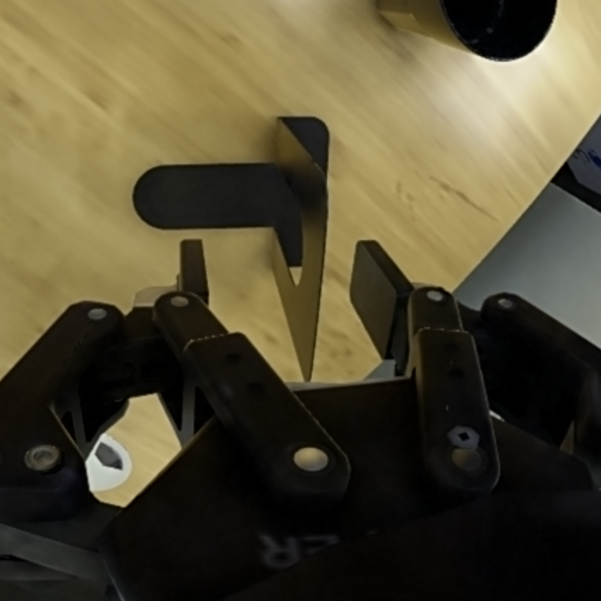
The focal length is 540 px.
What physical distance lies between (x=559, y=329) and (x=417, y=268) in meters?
0.339

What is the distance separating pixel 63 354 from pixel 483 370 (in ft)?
0.328

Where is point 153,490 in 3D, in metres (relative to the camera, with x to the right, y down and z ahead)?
(-0.020, 0.029, 0.076)

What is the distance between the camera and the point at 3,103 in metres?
0.322

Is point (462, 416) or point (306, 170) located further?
point (306, 170)

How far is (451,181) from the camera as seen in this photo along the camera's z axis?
0.424m

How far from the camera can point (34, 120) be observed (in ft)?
1.093

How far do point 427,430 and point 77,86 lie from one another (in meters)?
0.341

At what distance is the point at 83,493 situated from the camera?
0.248ft

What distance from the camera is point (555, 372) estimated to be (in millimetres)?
116

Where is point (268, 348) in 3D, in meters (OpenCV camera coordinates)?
(-0.026, 0.041, 0.466)

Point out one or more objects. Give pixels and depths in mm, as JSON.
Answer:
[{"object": "black metal bookend", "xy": [298, 219], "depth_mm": 410}]

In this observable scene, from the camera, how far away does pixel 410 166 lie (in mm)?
410

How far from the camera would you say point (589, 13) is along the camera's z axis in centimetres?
37.8

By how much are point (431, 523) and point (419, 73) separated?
1.264ft

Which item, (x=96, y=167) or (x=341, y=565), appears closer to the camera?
(x=341, y=565)

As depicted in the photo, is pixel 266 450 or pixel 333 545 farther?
pixel 266 450

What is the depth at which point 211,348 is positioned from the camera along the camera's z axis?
0.322 ft
